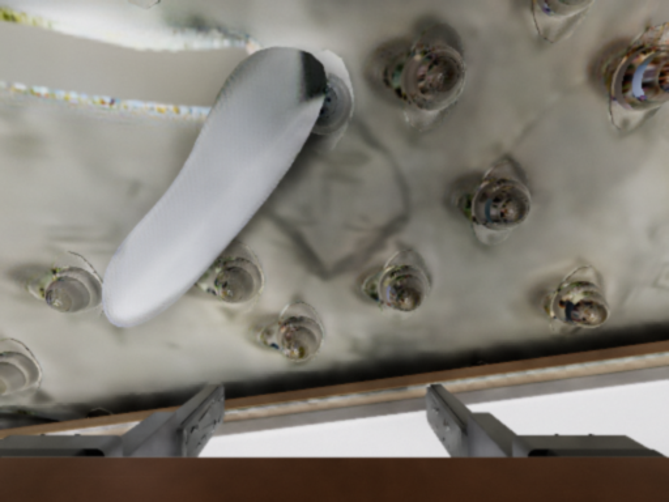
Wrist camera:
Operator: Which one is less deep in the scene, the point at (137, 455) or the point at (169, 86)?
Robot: the point at (137, 455)
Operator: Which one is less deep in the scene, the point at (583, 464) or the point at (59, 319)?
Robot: the point at (583, 464)
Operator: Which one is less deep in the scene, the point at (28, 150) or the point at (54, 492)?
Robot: the point at (54, 492)
